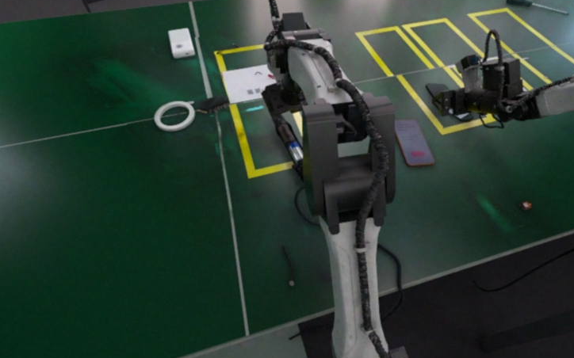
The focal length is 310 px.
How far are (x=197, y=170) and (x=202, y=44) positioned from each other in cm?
54.4

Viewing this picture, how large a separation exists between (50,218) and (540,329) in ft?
4.123

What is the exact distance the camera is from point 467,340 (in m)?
1.128

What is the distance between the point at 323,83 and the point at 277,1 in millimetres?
1085

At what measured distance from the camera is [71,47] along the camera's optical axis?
1065 millimetres

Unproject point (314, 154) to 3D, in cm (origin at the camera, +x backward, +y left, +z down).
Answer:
(-30.5, -2.8, -2.5)

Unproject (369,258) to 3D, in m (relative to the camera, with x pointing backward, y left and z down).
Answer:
(-0.352, -0.095, 0.090)

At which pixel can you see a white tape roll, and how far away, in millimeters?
(167,127), 829 millimeters

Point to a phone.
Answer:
[413,136]

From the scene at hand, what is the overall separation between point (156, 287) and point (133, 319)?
0.060 metres

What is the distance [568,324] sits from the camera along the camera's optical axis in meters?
0.747

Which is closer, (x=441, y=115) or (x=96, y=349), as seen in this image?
(x=96, y=349)

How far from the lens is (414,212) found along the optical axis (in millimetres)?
679

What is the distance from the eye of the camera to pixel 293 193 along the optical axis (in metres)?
0.716

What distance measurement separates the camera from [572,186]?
0.706 meters

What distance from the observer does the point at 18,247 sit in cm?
66.2

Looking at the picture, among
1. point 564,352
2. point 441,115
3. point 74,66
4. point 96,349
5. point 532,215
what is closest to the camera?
point 96,349

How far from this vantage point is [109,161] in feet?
2.565

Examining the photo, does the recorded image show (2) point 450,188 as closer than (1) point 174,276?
No
